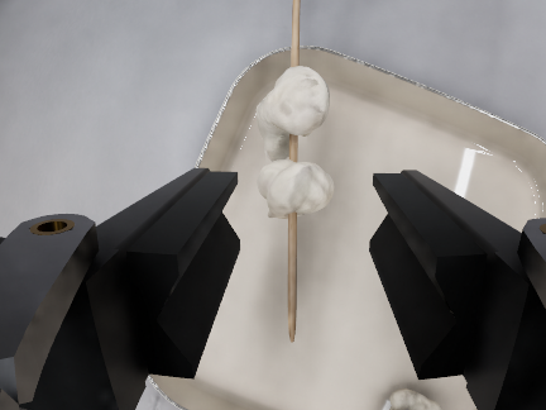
camera proximity the spot at column 209, row 63 vs the tan wooden skewer at column 293, row 227: tan wooden skewer at column 293, row 227
distance from camera to the spot at column 470, row 25 (inches): 6.6
the spot at column 362, row 396 camera range (inches): 6.0
